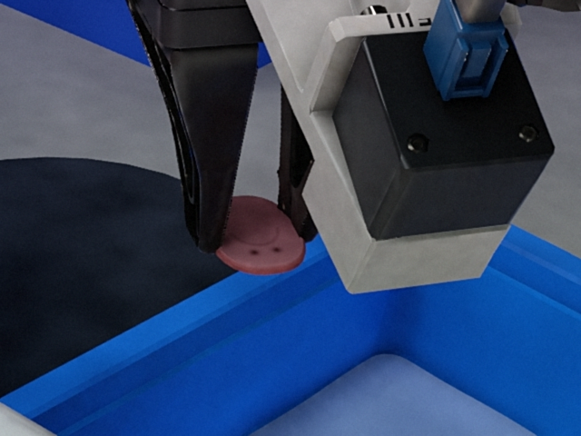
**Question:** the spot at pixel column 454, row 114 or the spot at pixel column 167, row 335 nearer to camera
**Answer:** The spot at pixel column 454, row 114, it seems.

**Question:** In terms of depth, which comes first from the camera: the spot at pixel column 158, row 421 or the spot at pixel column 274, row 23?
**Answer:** The nearer one is the spot at pixel column 274, row 23.

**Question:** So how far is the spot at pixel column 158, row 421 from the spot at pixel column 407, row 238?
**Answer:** Close to 16.2 in.

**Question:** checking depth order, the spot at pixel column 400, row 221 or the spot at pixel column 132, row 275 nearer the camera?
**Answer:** The spot at pixel column 400, row 221 is the nearer one.

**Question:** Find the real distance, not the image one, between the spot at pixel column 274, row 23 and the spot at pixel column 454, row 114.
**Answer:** Straight line: 1.9 in.

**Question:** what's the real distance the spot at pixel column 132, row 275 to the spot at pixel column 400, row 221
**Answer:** It comes to 28.0 in.

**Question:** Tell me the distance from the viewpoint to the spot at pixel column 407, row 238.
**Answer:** Roughly 11.9 in from the viewpoint.

